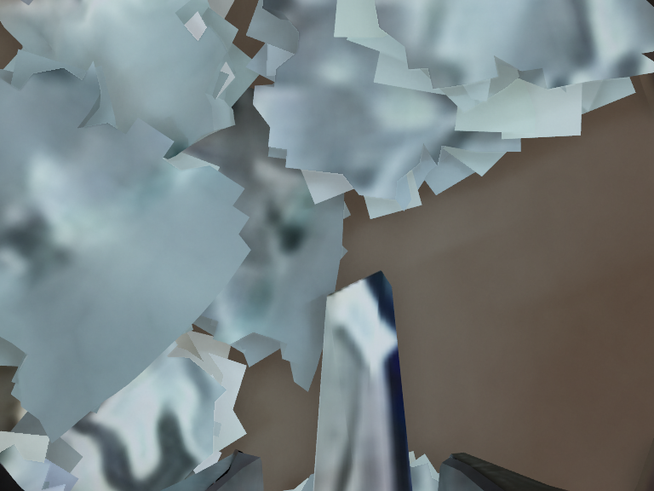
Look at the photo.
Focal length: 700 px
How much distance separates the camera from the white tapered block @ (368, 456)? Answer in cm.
Close to 14.7 cm.
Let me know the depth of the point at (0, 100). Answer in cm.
Depth: 12.8 cm.
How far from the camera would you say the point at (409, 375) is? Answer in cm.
17.9 cm from the camera.
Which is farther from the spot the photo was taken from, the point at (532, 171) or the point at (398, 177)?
The point at (532, 171) is more distant.
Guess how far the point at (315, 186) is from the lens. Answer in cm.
Around 15.3 cm.
